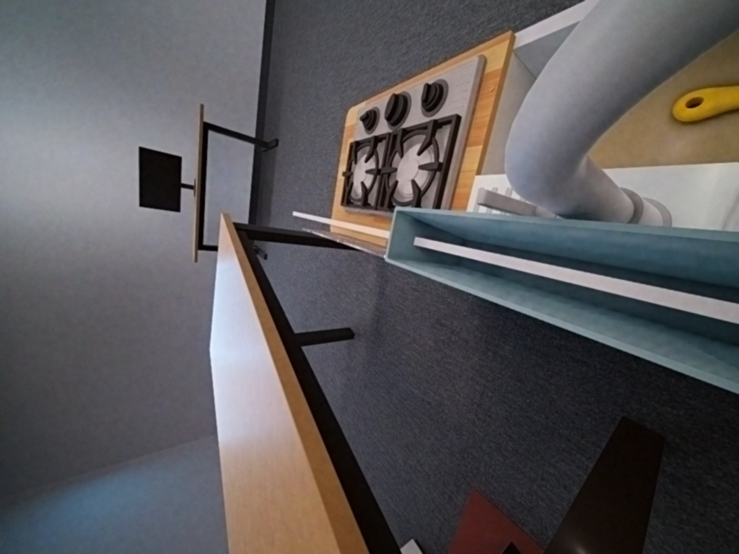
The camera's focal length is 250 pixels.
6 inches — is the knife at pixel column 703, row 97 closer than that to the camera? Nope
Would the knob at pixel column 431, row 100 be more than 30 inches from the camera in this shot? Nope
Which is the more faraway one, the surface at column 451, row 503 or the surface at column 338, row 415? The surface at column 338, row 415
